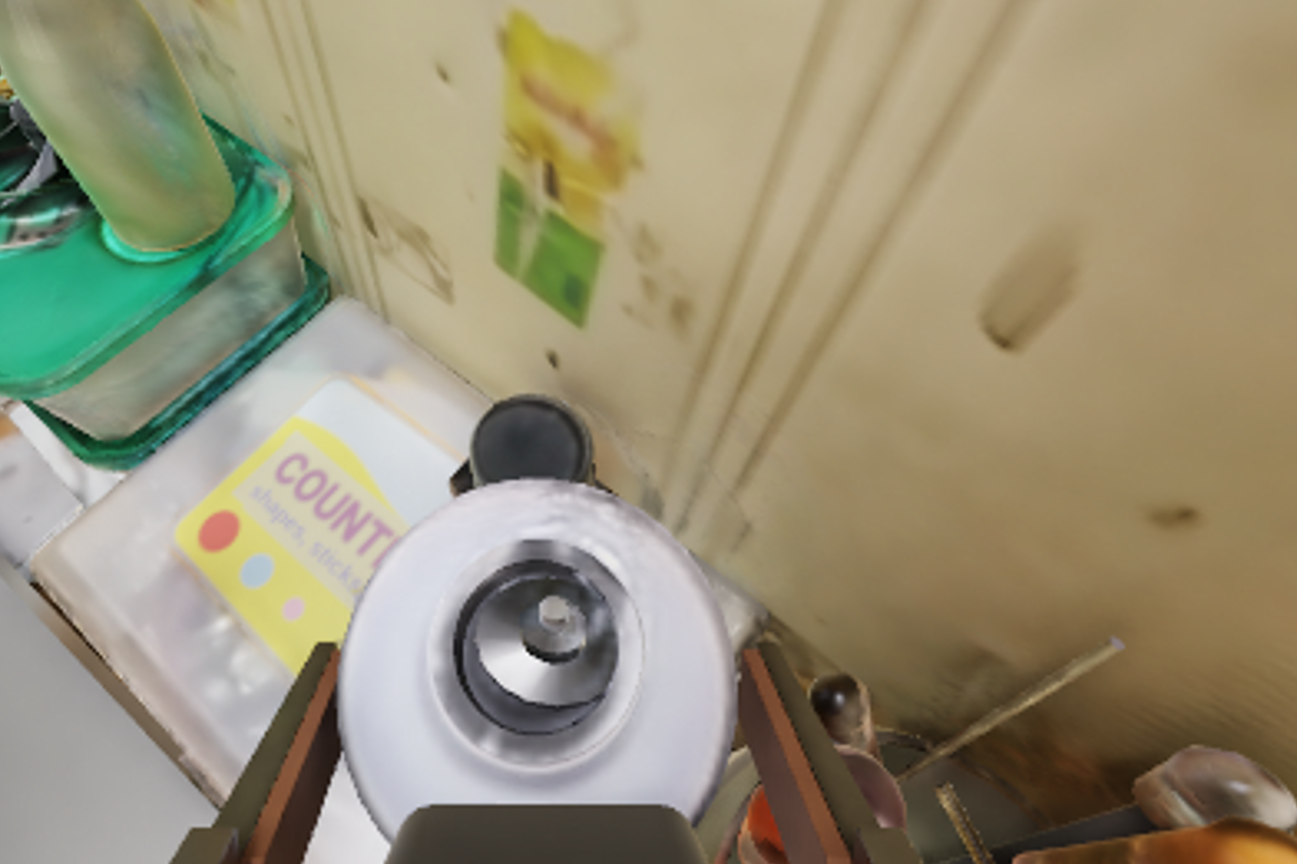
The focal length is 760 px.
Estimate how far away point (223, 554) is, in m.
0.327
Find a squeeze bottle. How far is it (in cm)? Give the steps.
Pixel: (150, 120)
Endpoints: (31, 115), (159, 30)
Size in pixels = sqrt((159 - 31)**2 + (115 - 30)**2) = 154 px
Actual size ~ 5.2 cm
Depth = focal length * actual size / size in pixels = 760 * 5.2 / 154 = 25.7 cm
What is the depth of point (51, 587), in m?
0.319
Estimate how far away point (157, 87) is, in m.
0.273
